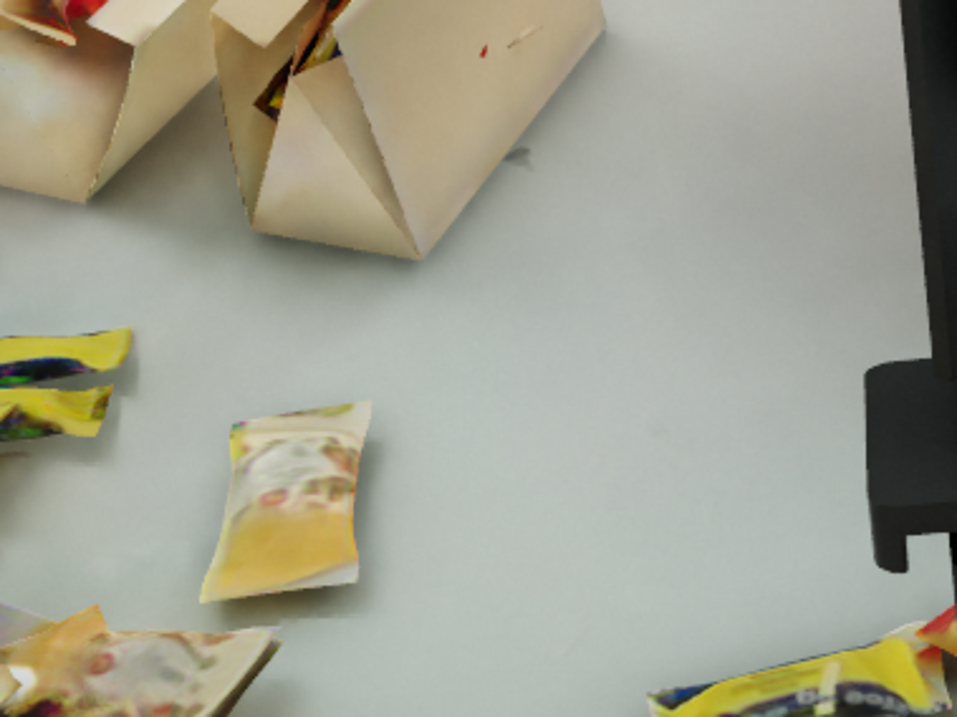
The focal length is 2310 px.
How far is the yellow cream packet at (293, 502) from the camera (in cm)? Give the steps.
Actual span ≈ 3.4 cm
Edges: (227, 497), (353, 507)
Span in pixels = √((353 − 227)² + (507 − 497)²) = 126 px
Distance = focal length × actual span ÷ span in pixels = 2310 × 3.4 ÷ 126 = 62.3 cm
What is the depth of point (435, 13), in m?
0.683
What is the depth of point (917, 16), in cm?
36.7
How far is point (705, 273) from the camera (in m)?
0.673
